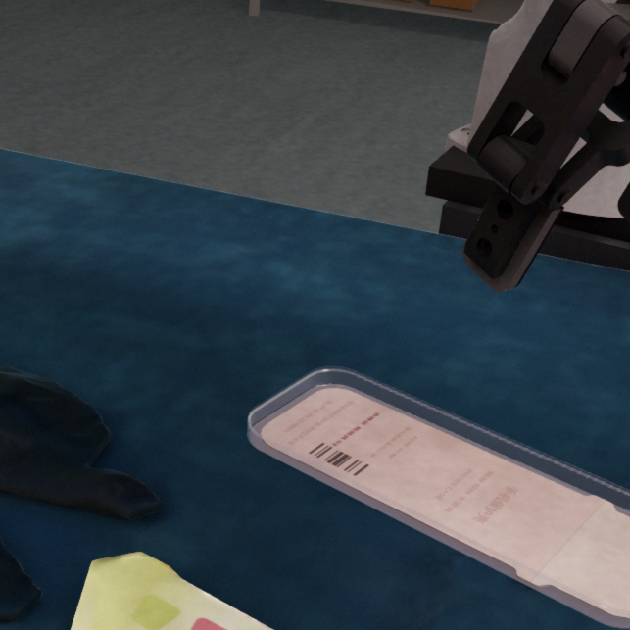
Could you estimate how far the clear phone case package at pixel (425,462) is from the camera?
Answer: 18.1 inches
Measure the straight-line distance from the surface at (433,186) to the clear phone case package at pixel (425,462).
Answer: 12.4 inches
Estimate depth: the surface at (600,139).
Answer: 14.0 inches
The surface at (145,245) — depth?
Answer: 25.3 inches
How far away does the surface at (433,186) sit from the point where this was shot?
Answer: 29.2 inches
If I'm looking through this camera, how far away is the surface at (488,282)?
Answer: 15.5 inches
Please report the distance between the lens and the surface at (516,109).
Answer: 13.7 inches
